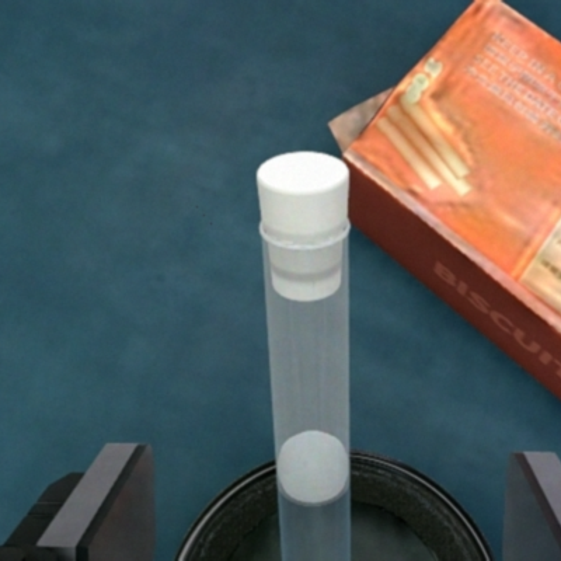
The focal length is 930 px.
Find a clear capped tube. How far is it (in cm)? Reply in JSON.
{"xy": [314, 514], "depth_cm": 23.0}
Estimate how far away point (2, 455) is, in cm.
33.1
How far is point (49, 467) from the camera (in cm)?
33.0
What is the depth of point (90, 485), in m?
0.13
